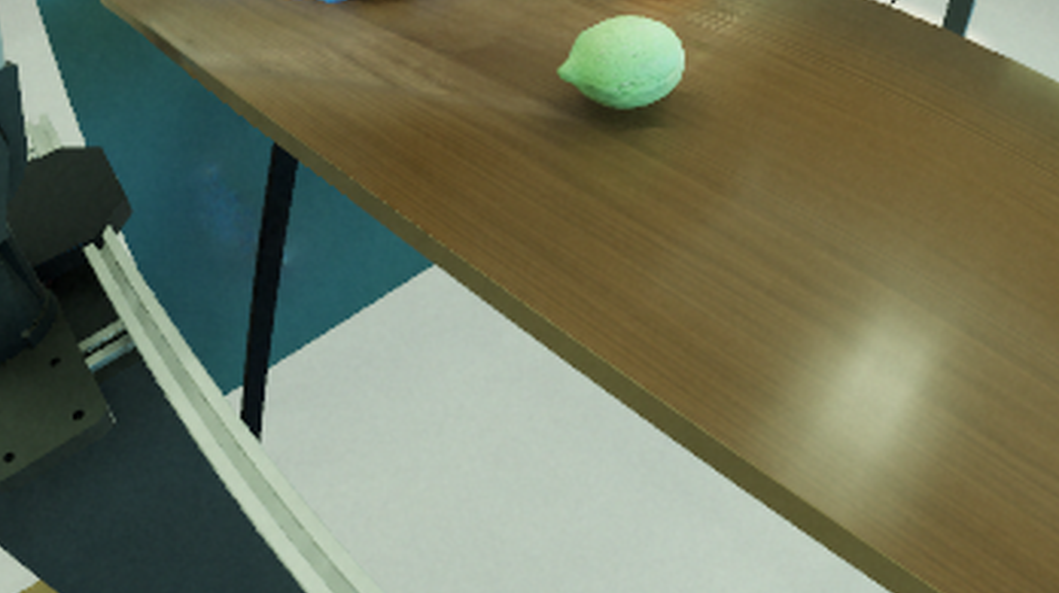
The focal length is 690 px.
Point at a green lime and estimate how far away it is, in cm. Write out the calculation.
Location: (649, 62)
Edges: (581, 34), (672, 88)
Size in the image = sqrt((672 - 581)**2 + (88 - 34)**2) = 106 px
True size ~ 4.9 cm
Depth = focal length * true size / size in the image = 690 * 4.9 / 106 = 31.9 cm
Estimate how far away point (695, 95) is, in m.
0.34
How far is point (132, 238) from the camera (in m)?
0.79
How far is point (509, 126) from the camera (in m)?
0.32
